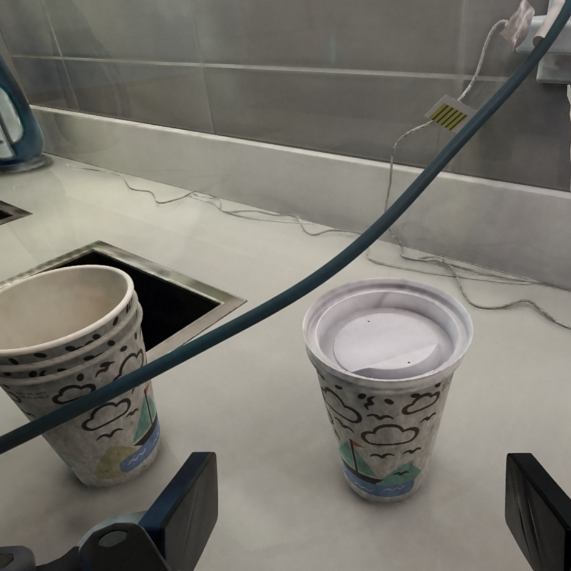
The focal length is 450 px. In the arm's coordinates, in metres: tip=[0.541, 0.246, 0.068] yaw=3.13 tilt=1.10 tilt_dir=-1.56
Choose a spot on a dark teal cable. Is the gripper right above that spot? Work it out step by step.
Dark teal cable: at (83, 404)
Going straight down, the gripper lands: below the picture
Gap right in the picture ≈ -0.144 m
Gap up in the picture ≈ 0.071 m
Picture right, in the arm's axes = (cos(yaw), sin(yaw)) = (cos(3.13), sin(3.13)) = (-1.000, 0.012)
Picture up, in the arm's axes = (-sin(yaw), cos(yaw)) = (-0.012, -1.000)
Move = gap right × picture right + gap up × picture up = -0.144 × (-1.000, 0.012) + 0.071 × (-0.012, -1.000) = (0.143, -0.073) m
Target = tip + move = (0.541, 0.246) + (0.143, -0.073) = (0.684, 0.173) m
Length of the move = √(0.143² + (-0.073)²) = 0.161 m
Lined up (within 0.02 m)? 0.161 ≥ 0.02, so no
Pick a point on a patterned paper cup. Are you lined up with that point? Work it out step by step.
Patterned paper cup: at (374, 419)
Going straight down, the gripper lands: below the picture
Gap right in the picture ≈ 0.007 m
Gap up in the picture ≈ 0.067 m
Picture right, in the arm's axes = (cos(yaw), sin(yaw)) = (cos(3.13), sin(3.13)) = (-1.000, 0.012)
Picture up, in the arm's axes = (-sin(yaw), cos(yaw)) = (-0.012, -1.000)
Move = gap right × picture right + gap up × picture up = 0.007 × (-1.000, 0.012) + 0.067 × (-0.012, -1.000) = (-0.008, -0.067) m
Target = tip + move = (0.541, 0.246) + (-0.008, -0.067) = (0.533, 0.179) m
Length of the move = √((-0.008)² + (-0.067)²) = 0.067 m
Lined up (within 0.02 m)? 0.067 ≥ 0.02, so no
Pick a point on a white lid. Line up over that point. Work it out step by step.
White lid: at (351, 320)
Going straight down, the gripper lands: below the picture
Gap right in the picture ≈ -0.004 m
Gap up in the picture ≈ 0.132 m
Picture right, in the arm's axes = (cos(yaw), sin(yaw)) = (cos(3.13), sin(3.13)) = (-1.000, 0.012)
Picture up, in the arm's axes = (-sin(yaw), cos(yaw)) = (-0.012, -1.000)
Move = gap right × picture right + gap up × picture up = -0.004 × (-1.000, 0.012) + 0.132 × (-0.012, -1.000) = (0.002, -0.132) m
Target = tip + move = (0.541, 0.246) + (0.002, -0.132) = (0.543, 0.114) m
Length of the move = √(0.002² + (-0.132)²) = 0.132 m
Already lined up (within 0.02 m)? 0.132 ≥ 0.02, so no
